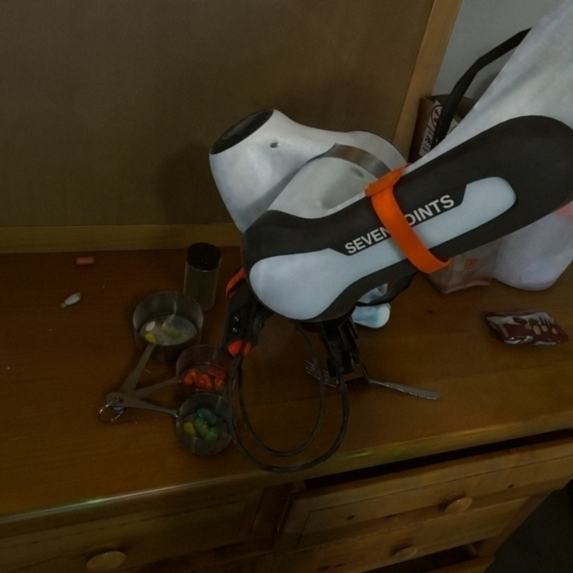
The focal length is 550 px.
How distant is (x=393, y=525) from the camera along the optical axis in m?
0.815

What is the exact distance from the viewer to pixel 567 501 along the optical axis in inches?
66.17

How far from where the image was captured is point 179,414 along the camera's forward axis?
57.9 cm

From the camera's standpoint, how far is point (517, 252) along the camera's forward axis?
899mm

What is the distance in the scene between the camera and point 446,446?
2.219ft

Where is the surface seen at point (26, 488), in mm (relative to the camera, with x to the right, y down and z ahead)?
(-245, 190, 519)

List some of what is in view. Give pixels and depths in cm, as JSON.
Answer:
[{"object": "fork", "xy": [431, 395], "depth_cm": 70.9}, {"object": "snack wrapper", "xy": [520, 330], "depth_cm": 79.9}, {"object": "jar", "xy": [204, 284], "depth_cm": 71.3}]

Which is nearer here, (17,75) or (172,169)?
(17,75)

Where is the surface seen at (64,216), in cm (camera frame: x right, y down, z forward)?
(-30.3, -9.6, 75.3)

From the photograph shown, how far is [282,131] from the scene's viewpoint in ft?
1.531

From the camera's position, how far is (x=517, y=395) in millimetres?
743

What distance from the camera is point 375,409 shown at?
2.218 feet

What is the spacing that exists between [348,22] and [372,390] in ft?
1.562

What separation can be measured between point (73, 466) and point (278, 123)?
384mm

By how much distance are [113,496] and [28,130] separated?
443 millimetres

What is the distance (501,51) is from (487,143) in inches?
3.37

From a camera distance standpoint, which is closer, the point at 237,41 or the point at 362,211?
the point at 362,211
